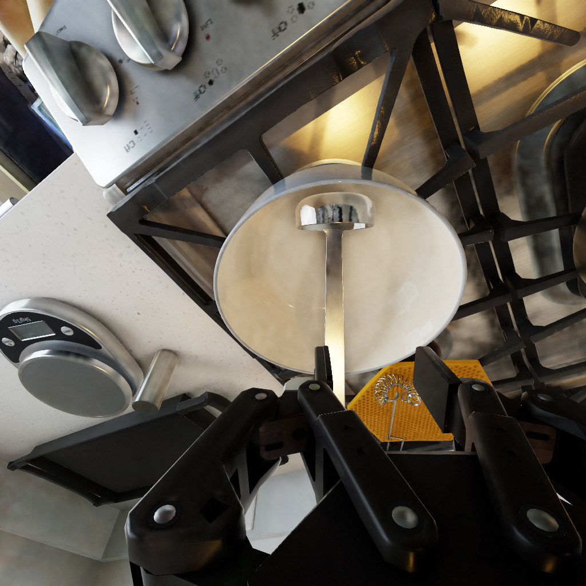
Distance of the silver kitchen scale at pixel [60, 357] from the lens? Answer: About 41.1 cm.
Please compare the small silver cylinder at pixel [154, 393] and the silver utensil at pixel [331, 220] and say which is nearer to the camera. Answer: The silver utensil.
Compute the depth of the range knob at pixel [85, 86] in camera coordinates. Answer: About 23.1 cm.
